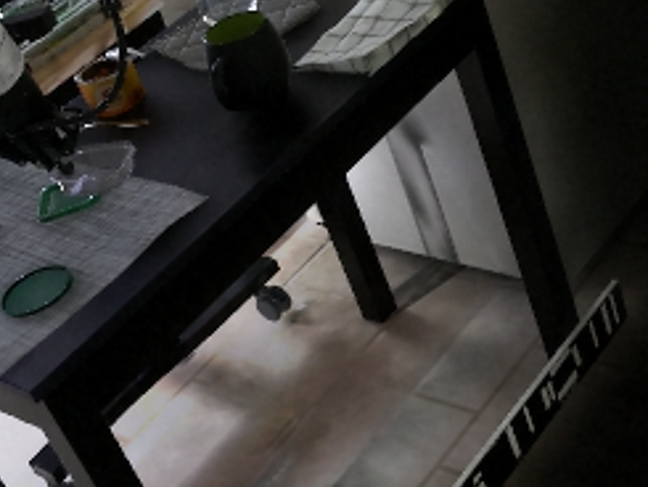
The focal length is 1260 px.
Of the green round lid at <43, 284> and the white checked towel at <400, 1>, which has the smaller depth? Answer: That's the green round lid.
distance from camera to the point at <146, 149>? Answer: About 1.68 meters from the camera.
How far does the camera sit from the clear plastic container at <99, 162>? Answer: It's 1.56 meters away.
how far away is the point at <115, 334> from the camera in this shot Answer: 1.41 meters, roughly.
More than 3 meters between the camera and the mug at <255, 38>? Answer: no
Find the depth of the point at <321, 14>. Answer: The depth is 1.85 meters.
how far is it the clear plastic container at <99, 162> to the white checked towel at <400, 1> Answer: Close to 0.49 meters.
